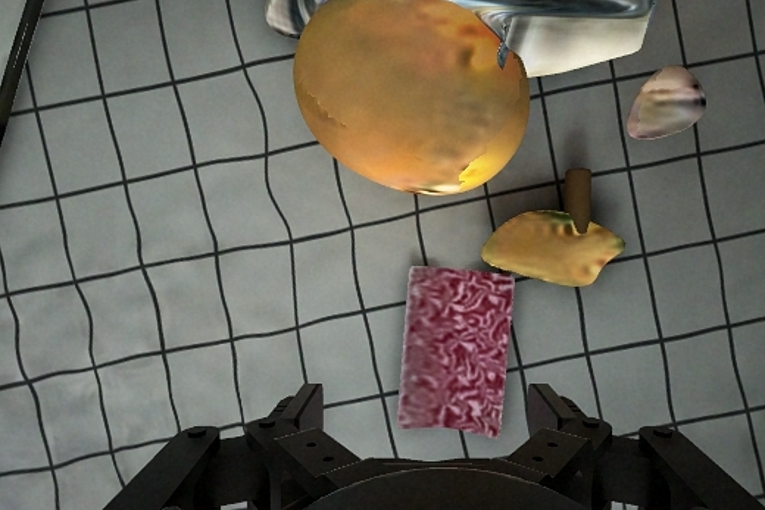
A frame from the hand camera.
[request] Please identify which of the pink marbled block located at (468,400) and the surface at (21,27) is closest to the gripper fingertips.
[reply] pink marbled block located at (468,400)
[request] What is the lateral distance, with direction, from the gripper tips to the surface at (408,321), in centimetres? Positive means right.
[reply] -0.8
[request] How far is the surface at (408,321) displaced vertically from the end effector's aim, in the end effector frame, in centimetres? Count down as positive.
[reply] -2.2
